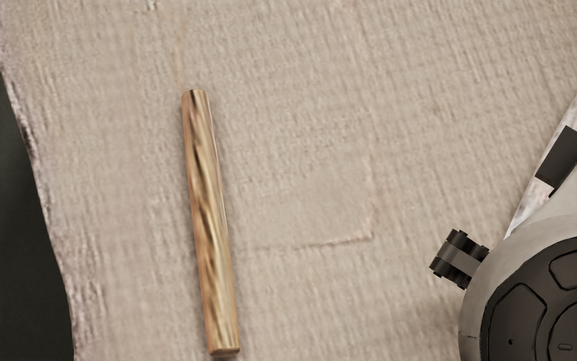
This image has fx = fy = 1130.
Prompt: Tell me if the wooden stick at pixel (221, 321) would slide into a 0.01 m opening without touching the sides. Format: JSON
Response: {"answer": false}

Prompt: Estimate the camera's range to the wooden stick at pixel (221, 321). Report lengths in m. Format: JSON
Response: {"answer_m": 0.651}

